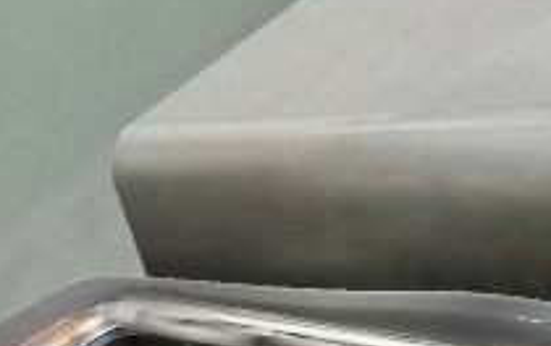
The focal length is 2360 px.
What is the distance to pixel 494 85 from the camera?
1.741 feet

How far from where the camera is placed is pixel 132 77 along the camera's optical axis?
37.30 inches

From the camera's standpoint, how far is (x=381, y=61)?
22.50 inches

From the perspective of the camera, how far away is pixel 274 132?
0.551 m

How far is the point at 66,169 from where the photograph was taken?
3.010 ft

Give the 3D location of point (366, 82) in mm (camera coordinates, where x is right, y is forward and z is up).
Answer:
(21, 561, 21)

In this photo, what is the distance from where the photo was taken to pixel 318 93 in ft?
1.852

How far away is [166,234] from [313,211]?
0.049 meters

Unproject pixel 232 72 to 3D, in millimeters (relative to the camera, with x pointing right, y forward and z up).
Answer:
(-11, 600, 26)

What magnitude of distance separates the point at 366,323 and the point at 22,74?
1.350 ft

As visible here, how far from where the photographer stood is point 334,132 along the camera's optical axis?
53.9cm

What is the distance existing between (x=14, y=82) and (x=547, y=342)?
45.5 cm

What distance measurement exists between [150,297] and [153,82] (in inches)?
15.92

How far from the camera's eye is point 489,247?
520 millimetres

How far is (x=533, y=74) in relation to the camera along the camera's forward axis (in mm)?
529

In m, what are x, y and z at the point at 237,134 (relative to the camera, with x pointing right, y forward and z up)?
(-0.009, 0.558, 0.009)
